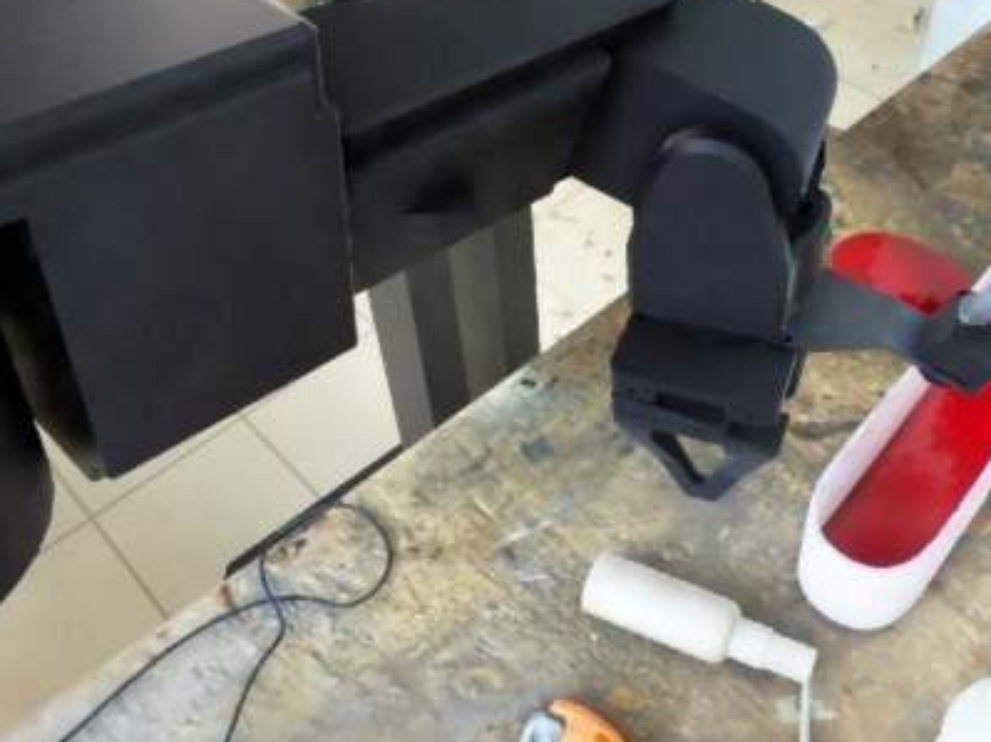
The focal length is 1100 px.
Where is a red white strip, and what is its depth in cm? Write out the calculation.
Pixel: (902, 480)
Edges: (871, 414), (988, 491)
Span in the image = √((988 − 871)² + (491 − 414)²) = 140 px
True span ≈ 7.2 cm
Depth = focal length × true span ÷ span in the image = 1100 × 7.2 ÷ 140 = 56.6 cm
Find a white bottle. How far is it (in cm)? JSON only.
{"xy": [674, 619], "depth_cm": 54.8}
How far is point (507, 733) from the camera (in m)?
0.547
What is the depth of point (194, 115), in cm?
23.0
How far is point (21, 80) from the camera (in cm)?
22.1
